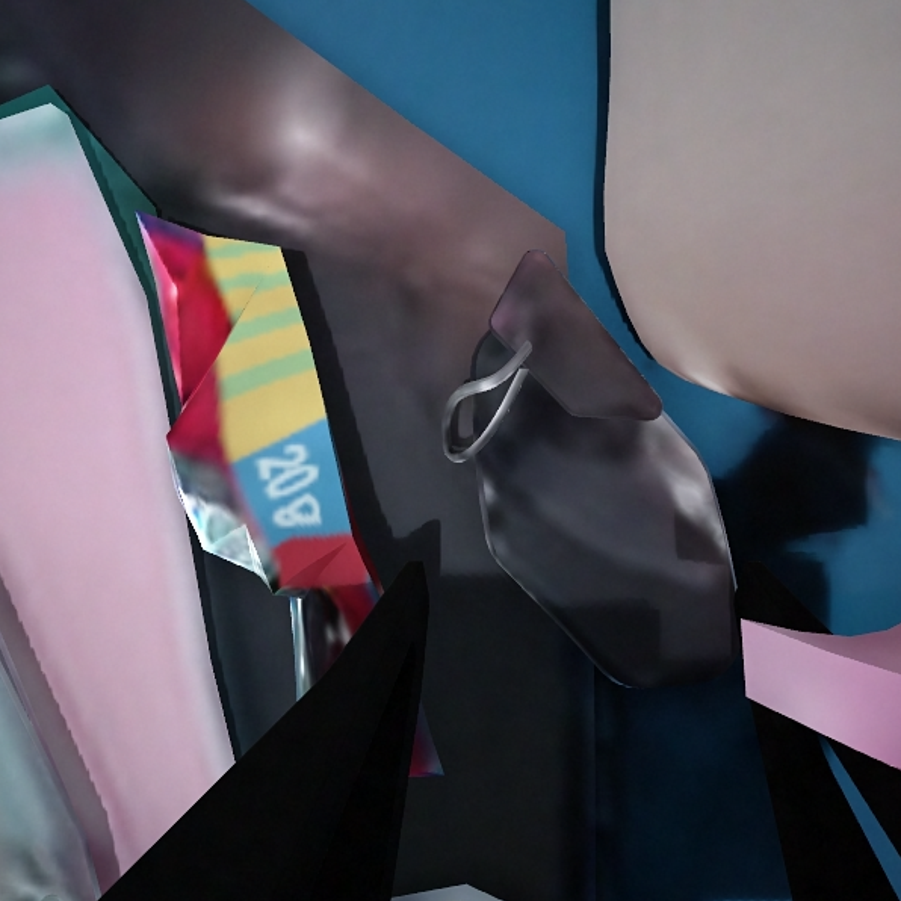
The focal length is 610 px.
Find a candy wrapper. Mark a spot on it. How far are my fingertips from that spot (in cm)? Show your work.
Where the fingertips would meet: at (582, 579), depth: about 12.7 cm
Candy wrapper: at (286, 467), depth: about 12.8 cm
Ahead = object depth - fingertip depth = 12.8 - 12.7 = 0.1 cm
Right of the fingertips: about -6.2 cm
Down from the fingertips: about -2.3 cm
Straight-line distance = sqrt(ahead^2 + right^2 + down^2) = sqrt(0.1^2 + (-6.2)^2 + (-2.3)^2) = 6.6 cm
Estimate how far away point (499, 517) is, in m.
0.128
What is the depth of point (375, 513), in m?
0.147
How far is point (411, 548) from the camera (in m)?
0.146
